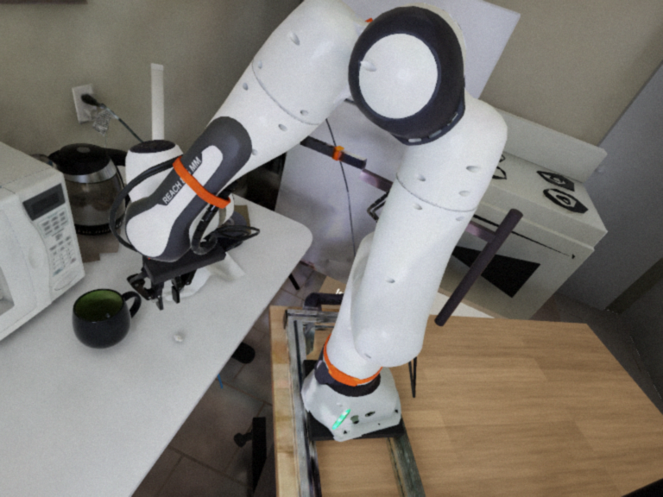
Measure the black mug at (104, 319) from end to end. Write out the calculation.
Actual size ~ 12.4 cm
Edge pixels: (102, 349), (108, 289)
Apparent size = sqrt((108 - 102)**2 + (349 - 289)**2) = 60 px
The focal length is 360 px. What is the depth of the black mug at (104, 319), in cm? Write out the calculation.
Depth = focal length * actual size / apparent size = 360 * 12.4 / 60 = 74.4 cm
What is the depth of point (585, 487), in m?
0.831
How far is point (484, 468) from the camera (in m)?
0.800
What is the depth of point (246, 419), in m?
1.479
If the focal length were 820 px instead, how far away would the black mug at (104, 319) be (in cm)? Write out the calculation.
Depth = focal length * actual size / apparent size = 820 * 12.4 / 60 = 169.5 cm
